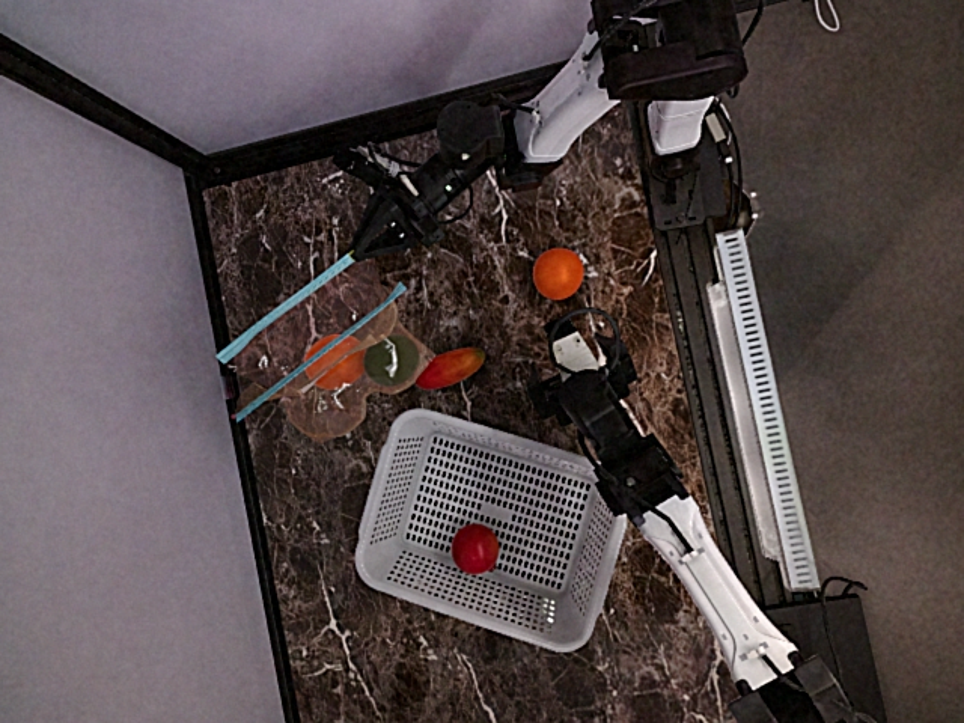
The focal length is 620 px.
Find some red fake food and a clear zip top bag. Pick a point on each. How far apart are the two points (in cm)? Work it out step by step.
Red fake food: at (473, 541), depth ~ 90.9 cm
Clear zip top bag: at (369, 306), depth ~ 81.9 cm
Offset in the image plane ~ 36.0 cm
Depth offset = 90.9 - 81.9 = 9.0 cm
Distance = sqrt(offset in the image plane**2 + depth offset**2) = sqrt(36.0**2 + 9.0**2) = 37.1 cm
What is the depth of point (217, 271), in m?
1.04
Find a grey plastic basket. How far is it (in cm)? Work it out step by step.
Location: (425, 425)
Opposite edges: (369, 491), (614, 567)
Apparent size = sqrt((614 - 369)**2 + (567 - 491)**2) = 257 px
True size ~ 35.7 cm
Distance = focal length * true size / apparent size = 620 * 35.7 / 257 = 86.1 cm
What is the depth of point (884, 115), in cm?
90.7
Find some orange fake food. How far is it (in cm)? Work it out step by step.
Location: (550, 270)
Opposite edges: (558, 248), (558, 299)
Apparent size = 299 - 248 = 51 px
True size ~ 7.4 cm
Distance = focal length * true size / apparent size = 620 * 7.4 / 51 = 90.0 cm
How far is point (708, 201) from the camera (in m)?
0.92
